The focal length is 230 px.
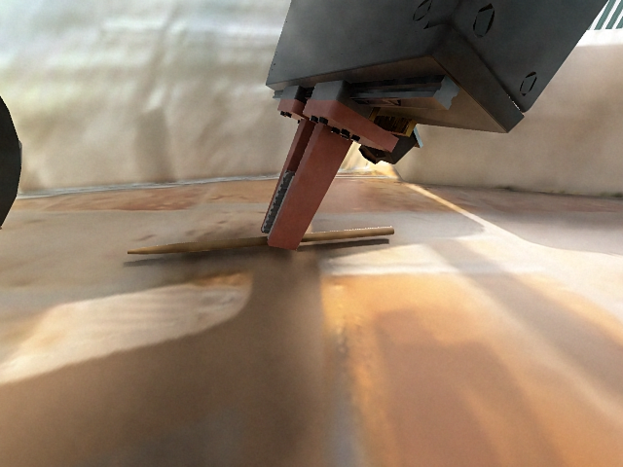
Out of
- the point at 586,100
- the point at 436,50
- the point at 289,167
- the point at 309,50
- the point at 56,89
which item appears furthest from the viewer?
the point at 586,100

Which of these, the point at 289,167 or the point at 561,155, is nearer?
the point at 289,167

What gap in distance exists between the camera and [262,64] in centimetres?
21.5

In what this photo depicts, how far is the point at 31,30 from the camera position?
0.15 m

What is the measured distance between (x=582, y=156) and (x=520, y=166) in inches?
1.82

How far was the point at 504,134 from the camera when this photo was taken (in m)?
0.24

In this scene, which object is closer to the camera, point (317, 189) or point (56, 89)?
point (317, 189)

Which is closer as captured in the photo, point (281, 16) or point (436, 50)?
point (436, 50)

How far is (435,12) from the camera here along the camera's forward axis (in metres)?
0.05

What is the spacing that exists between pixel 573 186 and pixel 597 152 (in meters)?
0.03

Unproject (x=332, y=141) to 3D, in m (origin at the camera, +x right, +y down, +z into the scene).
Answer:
(0.008, -0.046, 0.111)

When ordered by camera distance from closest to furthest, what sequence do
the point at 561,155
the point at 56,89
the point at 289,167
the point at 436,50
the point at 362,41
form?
the point at 436,50 → the point at 362,41 → the point at 289,167 → the point at 56,89 → the point at 561,155

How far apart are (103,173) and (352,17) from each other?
0.871 feet

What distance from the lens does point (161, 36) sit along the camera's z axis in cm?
17.7

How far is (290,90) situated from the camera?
0.12m

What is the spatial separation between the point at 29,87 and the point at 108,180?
0.09m

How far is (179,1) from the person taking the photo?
0.17m

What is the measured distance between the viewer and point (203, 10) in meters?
0.18

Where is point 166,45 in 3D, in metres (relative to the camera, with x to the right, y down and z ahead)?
(-0.130, -0.167, 0.181)

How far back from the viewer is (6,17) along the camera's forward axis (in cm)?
13.9

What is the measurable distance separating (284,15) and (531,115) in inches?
9.60

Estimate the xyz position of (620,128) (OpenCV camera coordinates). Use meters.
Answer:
(0.265, -0.095, 0.234)

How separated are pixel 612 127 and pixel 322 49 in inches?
11.57
